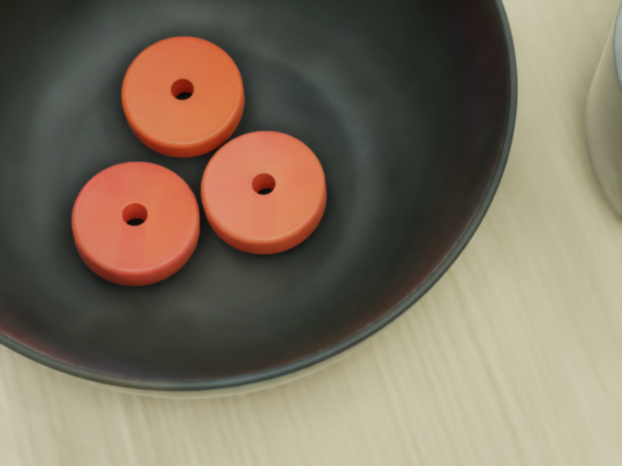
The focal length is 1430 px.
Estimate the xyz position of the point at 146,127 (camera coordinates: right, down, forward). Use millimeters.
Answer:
(-49, -32, 426)

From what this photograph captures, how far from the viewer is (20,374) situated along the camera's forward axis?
41.3cm

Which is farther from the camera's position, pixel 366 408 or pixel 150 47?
pixel 150 47

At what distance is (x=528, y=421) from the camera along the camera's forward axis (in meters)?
0.405

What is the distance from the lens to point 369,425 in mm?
405

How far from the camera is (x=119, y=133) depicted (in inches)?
17.24

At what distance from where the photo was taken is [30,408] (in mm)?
409

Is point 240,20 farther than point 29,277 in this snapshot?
Yes

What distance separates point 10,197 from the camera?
0.423m

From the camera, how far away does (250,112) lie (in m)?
0.440

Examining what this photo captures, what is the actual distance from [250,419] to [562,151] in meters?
0.126

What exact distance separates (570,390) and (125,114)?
0.154 meters

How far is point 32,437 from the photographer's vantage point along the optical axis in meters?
0.405

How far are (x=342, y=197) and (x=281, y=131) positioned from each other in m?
0.029

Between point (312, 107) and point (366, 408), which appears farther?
point (312, 107)

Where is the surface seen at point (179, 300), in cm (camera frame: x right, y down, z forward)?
(-3.8, 2.0, 41.7)

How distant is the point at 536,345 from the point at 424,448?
0.045 meters
